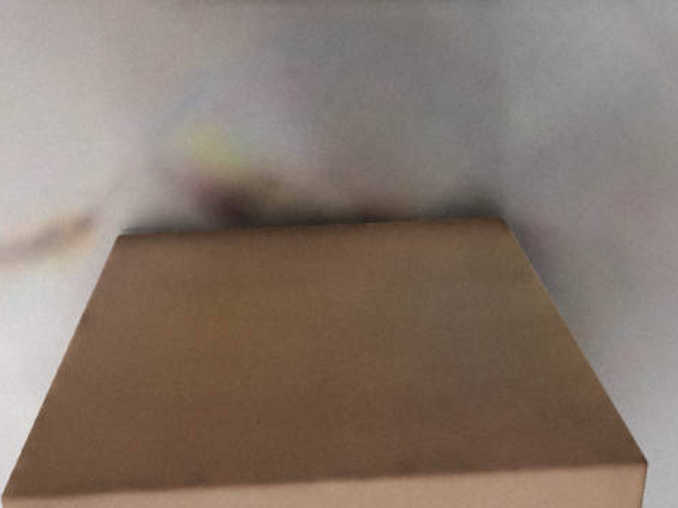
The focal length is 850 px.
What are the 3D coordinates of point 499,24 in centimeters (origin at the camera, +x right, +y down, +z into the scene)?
(2.3, -3.2, 12.0)

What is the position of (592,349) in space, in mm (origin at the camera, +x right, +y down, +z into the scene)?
(42, 16, 143)

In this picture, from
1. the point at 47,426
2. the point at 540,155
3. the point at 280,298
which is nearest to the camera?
the point at 47,426

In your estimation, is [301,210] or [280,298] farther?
[301,210]

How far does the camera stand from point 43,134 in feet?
0.398

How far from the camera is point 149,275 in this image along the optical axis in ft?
0.377

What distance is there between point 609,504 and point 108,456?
47 mm

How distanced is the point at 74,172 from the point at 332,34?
0.141 feet

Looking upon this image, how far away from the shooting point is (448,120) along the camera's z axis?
0.410ft

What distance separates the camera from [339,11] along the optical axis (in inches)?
4.62

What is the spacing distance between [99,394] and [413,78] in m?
0.063

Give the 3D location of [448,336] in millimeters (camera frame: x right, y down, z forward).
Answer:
(13, 10, 99)

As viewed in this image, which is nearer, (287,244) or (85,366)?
(85,366)

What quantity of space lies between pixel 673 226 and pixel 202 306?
0.076 m

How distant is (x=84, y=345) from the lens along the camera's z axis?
0.098 m

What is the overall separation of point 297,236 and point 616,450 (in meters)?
0.061

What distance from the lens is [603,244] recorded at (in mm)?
135

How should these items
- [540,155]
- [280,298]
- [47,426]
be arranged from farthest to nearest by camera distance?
1. [540,155]
2. [280,298]
3. [47,426]

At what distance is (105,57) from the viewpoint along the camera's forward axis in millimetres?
118

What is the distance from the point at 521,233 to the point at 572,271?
0.037ft

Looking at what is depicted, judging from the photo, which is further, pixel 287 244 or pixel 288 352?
pixel 287 244

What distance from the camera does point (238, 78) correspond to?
120 millimetres

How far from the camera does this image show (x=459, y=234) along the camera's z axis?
0.125 metres
